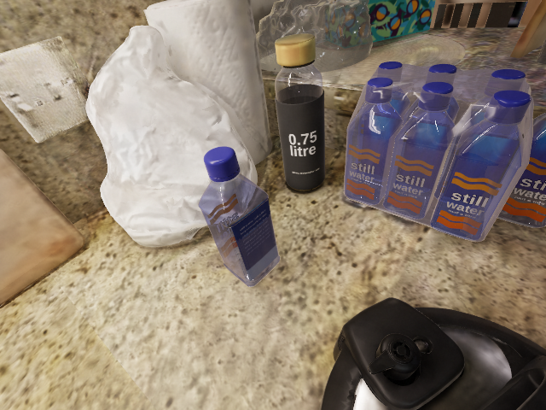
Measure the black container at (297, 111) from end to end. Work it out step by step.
Physical span ≈ 19.1 cm
Edges: (295, 68), (311, 188)
Span in pixels = √((311 - 295)² + (188 - 68)²) = 121 px
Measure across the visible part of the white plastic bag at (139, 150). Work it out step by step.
Physical span ≈ 20.6 cm
Edges: (102, 182), (208, 94)
Span in pixels = √((208 - 102)² + (182 - 94)²) = 138 px
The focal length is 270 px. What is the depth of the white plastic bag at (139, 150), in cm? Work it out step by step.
Depth = focal length · physical span / span in pixels = 270 · 20.6 / 138 = 40.3 cm
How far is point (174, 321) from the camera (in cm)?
33.3
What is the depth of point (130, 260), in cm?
41.6
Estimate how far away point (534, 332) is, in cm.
27.3
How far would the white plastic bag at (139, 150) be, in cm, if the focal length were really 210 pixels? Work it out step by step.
Depth = focal length · physical span / span in pixels = 210 · 20.6 / 138 = 31.3 cm
